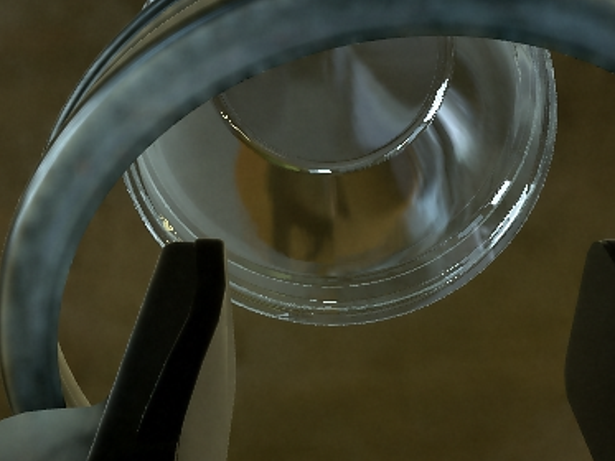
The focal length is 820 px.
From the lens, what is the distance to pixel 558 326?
254 mm

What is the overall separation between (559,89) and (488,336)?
0.262 ft

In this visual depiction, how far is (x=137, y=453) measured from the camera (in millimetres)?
62

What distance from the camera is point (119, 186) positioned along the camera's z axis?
0.231m

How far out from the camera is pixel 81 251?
9.45 inches

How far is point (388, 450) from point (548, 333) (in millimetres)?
67

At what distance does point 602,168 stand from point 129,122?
18.6 cm

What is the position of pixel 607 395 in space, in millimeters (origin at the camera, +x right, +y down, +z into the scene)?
(32, 18, 87)

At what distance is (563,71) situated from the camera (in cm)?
21.7

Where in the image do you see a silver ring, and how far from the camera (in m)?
(177, 63), 0.069 m

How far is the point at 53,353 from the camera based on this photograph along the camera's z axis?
0.271 ft

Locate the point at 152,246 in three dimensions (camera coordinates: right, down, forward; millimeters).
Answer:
(-45, 5, 239)

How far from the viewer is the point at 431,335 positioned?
25.5cm

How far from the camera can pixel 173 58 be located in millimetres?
69
